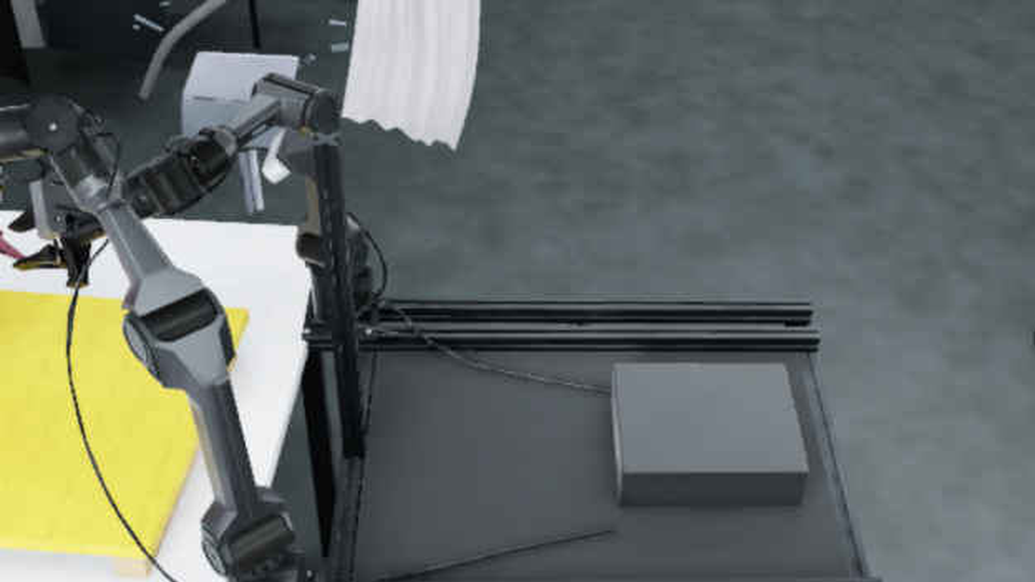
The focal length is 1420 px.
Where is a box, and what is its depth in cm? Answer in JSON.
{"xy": [745, 451], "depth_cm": 199.6}
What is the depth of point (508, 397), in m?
2.156
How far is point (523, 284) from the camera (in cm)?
356.7
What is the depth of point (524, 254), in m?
3.662
